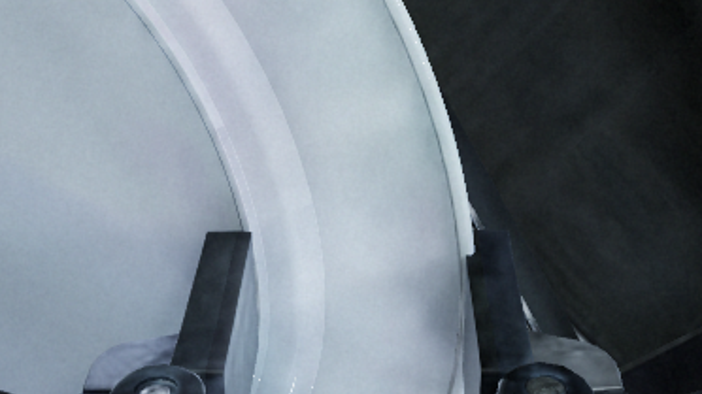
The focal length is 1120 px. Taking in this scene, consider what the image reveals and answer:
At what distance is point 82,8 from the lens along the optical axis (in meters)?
0.175

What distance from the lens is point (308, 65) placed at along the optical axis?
165 mm

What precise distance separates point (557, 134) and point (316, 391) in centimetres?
79.5

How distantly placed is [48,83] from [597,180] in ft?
2.676

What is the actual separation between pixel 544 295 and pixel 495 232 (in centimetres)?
5.9

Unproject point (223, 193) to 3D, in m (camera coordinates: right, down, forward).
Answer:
(-0.020, -0.001, 0.176)

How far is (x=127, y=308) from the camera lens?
0.660 ft

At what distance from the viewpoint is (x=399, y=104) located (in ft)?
0.535

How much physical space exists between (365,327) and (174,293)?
3.4cm

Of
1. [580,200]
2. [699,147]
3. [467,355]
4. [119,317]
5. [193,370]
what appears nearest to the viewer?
[193,370]

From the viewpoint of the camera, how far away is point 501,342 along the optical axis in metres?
0.150

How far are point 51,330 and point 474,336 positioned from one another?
9.7cm

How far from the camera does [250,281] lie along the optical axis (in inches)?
6.83

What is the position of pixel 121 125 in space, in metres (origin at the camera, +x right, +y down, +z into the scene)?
(-0.037, -0.012, 0.182)

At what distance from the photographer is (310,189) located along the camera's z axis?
0.569ft

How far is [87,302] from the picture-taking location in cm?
20.7

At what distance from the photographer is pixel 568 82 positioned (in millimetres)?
942

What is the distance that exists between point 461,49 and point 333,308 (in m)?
0.811

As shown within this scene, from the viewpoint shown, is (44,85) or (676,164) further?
(676,164)

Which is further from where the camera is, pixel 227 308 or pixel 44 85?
pixel 44 85

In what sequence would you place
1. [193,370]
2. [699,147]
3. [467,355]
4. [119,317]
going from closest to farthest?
[193,370] < [467,355] < [119,317] < [699,147]

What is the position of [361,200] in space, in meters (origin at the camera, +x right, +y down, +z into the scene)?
(0.002, 0.001, 0.171)

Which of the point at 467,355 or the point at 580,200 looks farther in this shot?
the point at 580,200
